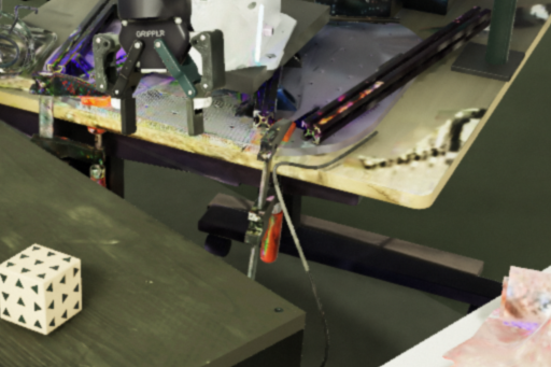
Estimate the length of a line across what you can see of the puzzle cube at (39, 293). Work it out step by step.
Actual size ≈ 8.8 cm
Edges: (38, 245), (41, 332)
Apparent size = √((41 − 38)² + (332 − 245)²) = 87 px
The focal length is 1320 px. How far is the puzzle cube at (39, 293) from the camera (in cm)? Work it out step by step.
Distance = focal length × actual size ÷ apparent size = 1320 × 8.8 ÷ 87 = 133.5 cm
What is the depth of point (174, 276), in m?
1.340
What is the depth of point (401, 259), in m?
2.580
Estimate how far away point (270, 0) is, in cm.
172.1
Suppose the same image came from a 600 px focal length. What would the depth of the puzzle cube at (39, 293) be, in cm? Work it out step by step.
Distance = focal length × actual size ÷ apparent size = 600 × 8.8 ÷ 87 = 60.7 cm
